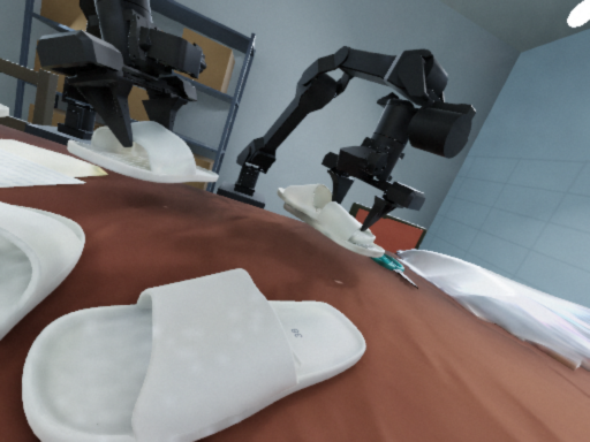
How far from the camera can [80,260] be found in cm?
21.8

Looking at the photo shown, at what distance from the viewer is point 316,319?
0.250 meters

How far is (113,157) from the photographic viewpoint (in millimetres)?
322

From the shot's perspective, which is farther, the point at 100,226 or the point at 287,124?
the point at 287,124

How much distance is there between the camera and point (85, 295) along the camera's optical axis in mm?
186

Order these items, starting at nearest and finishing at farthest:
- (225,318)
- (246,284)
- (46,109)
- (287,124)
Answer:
(225,318) → (246,284) → (287,124) → (46,109)

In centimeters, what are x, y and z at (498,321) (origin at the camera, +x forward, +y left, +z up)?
(45.5, -36.8, -18.3)

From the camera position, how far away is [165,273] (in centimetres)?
24.5

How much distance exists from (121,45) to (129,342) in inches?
12.60

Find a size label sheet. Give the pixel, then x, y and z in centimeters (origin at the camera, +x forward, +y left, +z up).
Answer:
(35, 175), at (34.0, 35.2, 6.2)

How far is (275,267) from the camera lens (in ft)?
1.145

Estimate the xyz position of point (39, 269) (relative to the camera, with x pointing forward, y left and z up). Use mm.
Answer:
(150, 152, -29)

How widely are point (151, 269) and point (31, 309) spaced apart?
9.0 centimetres

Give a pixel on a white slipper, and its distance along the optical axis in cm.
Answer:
[165,155], 32.2 cm

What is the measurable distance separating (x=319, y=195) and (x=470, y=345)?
1.187ft

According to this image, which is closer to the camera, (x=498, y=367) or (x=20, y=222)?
(x=20, y=222)

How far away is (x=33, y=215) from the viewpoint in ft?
0.630

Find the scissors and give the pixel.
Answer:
[396,268]

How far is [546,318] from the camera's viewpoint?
0.448 metres

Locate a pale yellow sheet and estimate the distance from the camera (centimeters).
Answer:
(67, 164), 43.0 centimeters

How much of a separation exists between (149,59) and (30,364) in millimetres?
325
